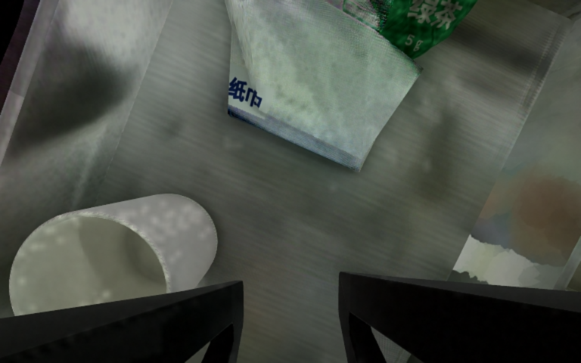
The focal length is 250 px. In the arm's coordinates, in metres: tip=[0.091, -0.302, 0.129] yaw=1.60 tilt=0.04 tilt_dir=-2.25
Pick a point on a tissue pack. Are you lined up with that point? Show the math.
Tissue pack: pixel (330, 75)
Going straight down, the gripper lands at: (295, 217)
Offset right in the picture ≈ 0.026 m
Offset up in the picture ≈ 0.109 m
Picture right, in the arm's axes = (cos(yaw), sin(yaw)) = (cos(1.60), sin(1.60)) = (-0.029, 1.000)
Picture up, in the arm's axes = (-sin(yaw), cos(yaw)) = (-1.000, -0.029)
Move = offset right × picture right + offset up × picture up = 0.026 × (-0.029, 1.000) + 0.109 × (-1.000, -0.029) = (-0.110, 0.023) m
Target = tip + move = (0.091, -0.302) + (-0.110, 0.023) = (-0.019, -0.279) m
Distance to move = √((-0.110)² + 0.023²) = 0.112 m
Lined up (within 0.02 m)? 0.112 ≥ 0.02, so no
